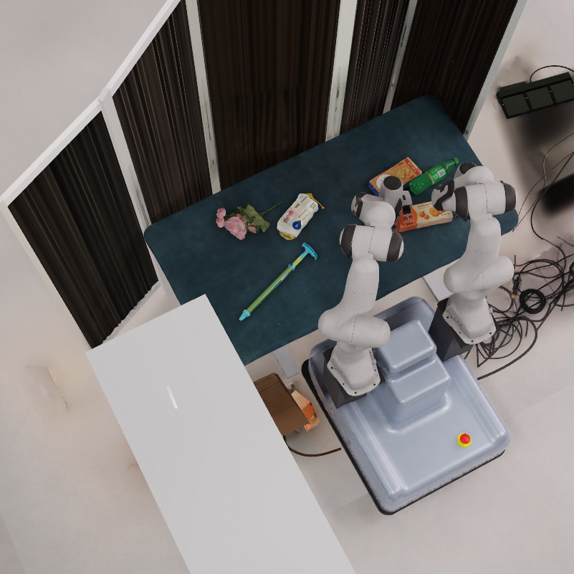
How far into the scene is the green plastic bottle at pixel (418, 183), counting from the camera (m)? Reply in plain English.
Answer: The green plastic bottle at pixel (418, 183) is at a depth of 4.10m.
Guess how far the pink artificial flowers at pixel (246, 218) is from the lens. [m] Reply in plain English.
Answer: The range from the camera to the pink artificial flowers at pixel (246, 218) is 4.06m.
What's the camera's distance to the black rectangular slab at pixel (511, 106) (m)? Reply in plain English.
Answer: The scene depth at the black rectangular slab at pixel (511, 106) is 5.15m.
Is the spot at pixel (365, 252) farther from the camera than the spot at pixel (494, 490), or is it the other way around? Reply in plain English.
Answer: Of the spot at pixel (365, 252) and the spot at pixel (494, 490), the camera is farther from the spot at pixel (494, 490).
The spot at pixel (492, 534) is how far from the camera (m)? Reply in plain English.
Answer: From the lens, the spot at pixel (492, 534) is about 4.35m away.
